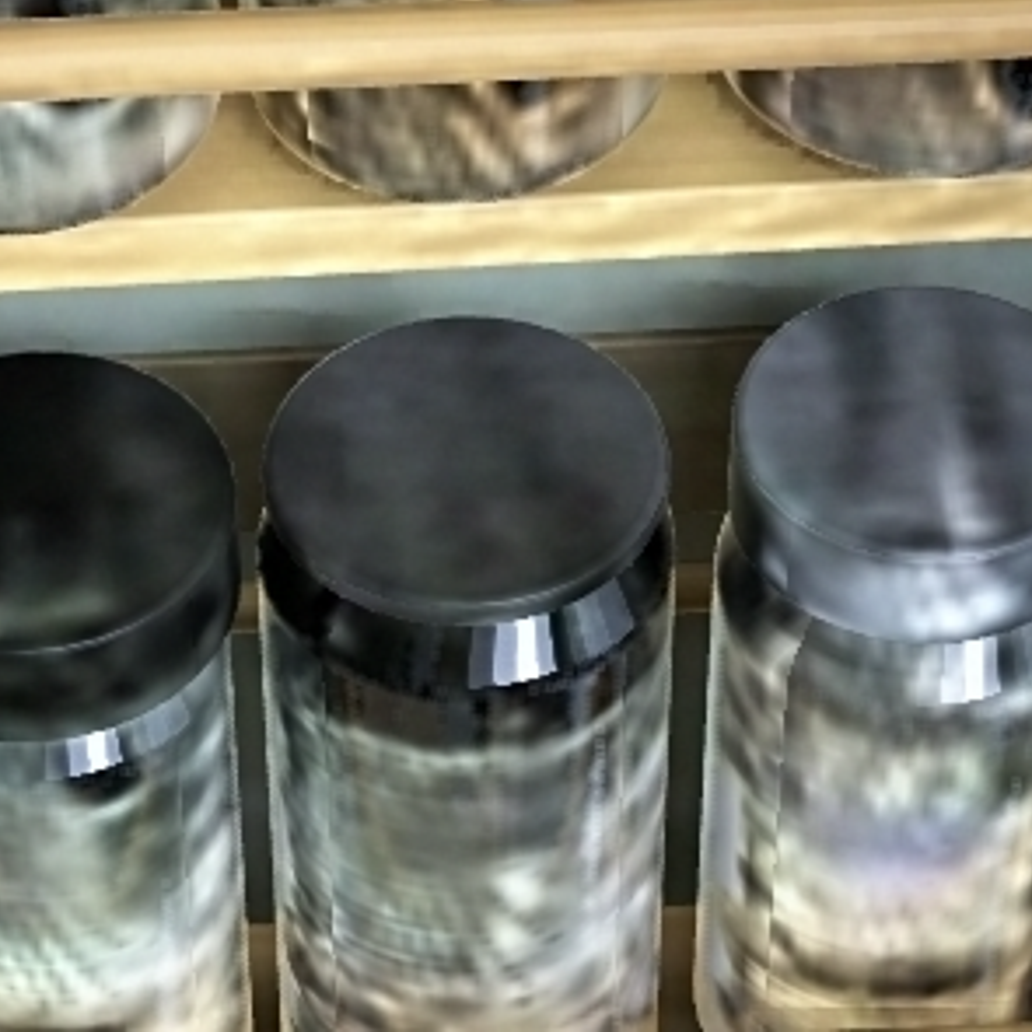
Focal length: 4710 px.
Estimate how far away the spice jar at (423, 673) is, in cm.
53.1
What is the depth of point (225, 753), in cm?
54.2
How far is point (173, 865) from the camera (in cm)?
54.2
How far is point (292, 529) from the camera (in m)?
0.51
